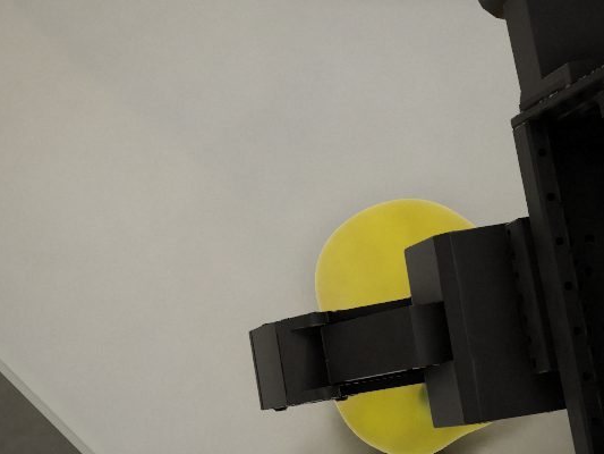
Measured from the camera, the surface at [389, 178] is 745 millimeters away.
The distance from the surface at [602, 39] to the surface at [170, 60] is 332 millimeters.
A straight line from the surface at [112, 87] to the surface at [427, 65] would be 134 millimeters long.
The camera is separated from the surface at [112, 87] by 774 millimeters.
